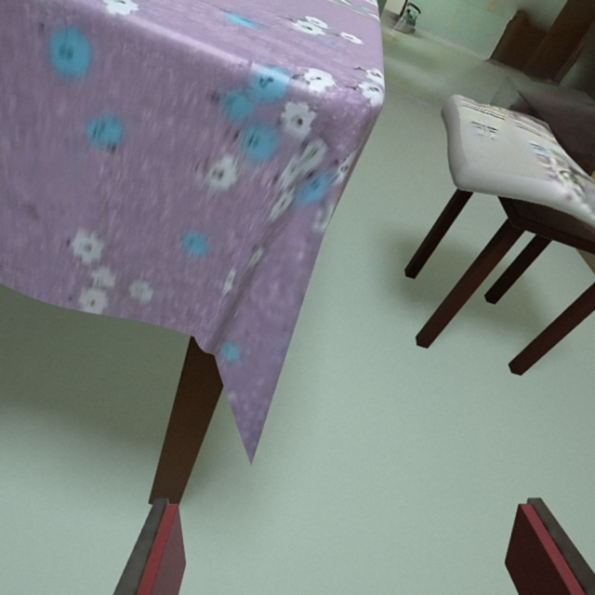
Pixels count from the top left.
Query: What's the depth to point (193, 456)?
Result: That's 24.7 in.
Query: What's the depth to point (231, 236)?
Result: That's 12.5 in.
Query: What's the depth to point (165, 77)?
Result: That's 10.2 in.
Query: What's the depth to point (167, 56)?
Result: That's 10.0 in.
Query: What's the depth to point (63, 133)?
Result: That's 11.1 in.
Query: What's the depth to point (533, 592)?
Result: That's 4.5 in.
